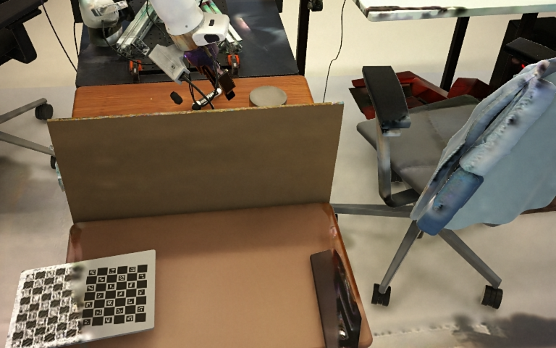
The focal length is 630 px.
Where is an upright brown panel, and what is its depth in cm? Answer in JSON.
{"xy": [229, 143], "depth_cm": 134.3}
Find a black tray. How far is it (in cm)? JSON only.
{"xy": [344, 321], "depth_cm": 124.6}
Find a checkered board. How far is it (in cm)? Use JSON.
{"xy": [51, 312], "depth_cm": 120.5}
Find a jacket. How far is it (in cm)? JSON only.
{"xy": [524, 146], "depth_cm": 146.2}
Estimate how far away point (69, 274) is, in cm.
127.5
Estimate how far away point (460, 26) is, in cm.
275.8
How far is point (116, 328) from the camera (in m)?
1.185
